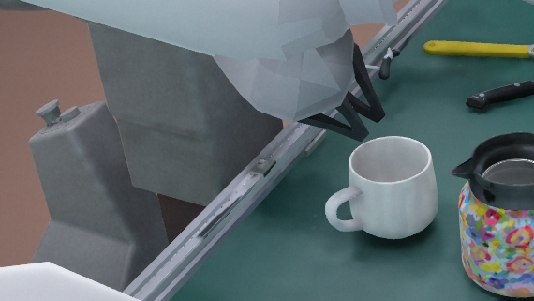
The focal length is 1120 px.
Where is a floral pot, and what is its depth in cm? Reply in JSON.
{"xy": [526, 242], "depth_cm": 104.4}
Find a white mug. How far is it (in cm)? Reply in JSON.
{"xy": [382, 176], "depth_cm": 123.0}
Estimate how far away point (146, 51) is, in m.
1.356
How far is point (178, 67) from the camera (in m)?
1.342
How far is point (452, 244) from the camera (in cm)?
117.2
